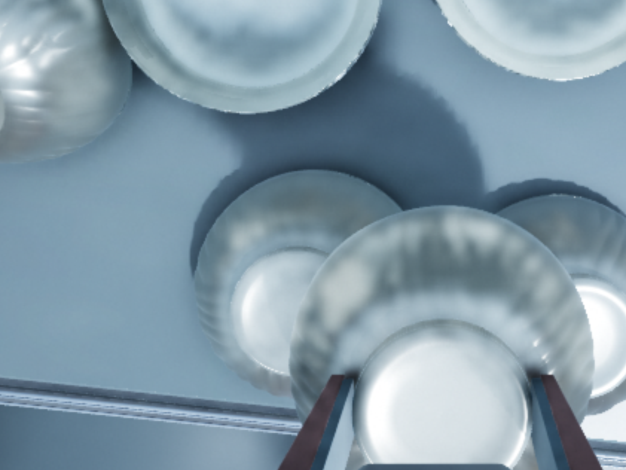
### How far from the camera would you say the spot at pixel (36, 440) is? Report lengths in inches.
About 64.2 in

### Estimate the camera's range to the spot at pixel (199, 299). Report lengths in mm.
About 310 mm

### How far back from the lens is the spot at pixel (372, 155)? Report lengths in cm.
About 30.7 cm

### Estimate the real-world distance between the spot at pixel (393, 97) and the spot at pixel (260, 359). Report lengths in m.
About 0.137 m

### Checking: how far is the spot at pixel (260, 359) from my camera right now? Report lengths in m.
About 0.284 m

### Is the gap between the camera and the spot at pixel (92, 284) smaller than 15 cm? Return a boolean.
False

